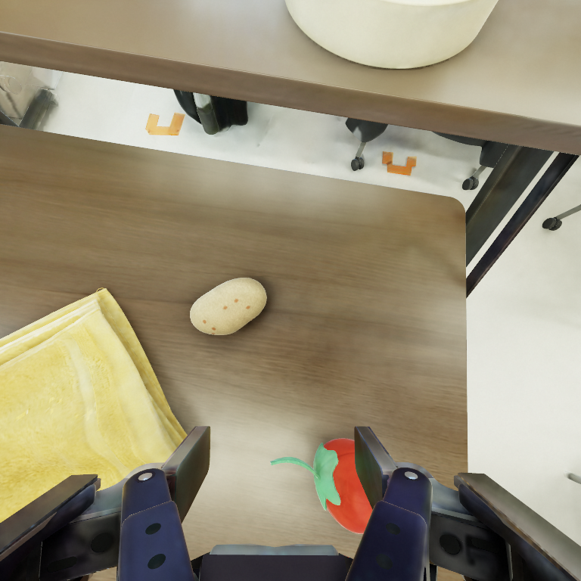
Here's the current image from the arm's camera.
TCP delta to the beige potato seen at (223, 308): left by 4.8 cm, then up by 7.2 cm, then forward by 4.9 cm
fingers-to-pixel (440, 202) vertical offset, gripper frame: up by 18.4 cm
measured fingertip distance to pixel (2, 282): 28.5 cm
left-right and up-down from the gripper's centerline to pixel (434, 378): right by 13.1 cm, then up by 1.1 cm
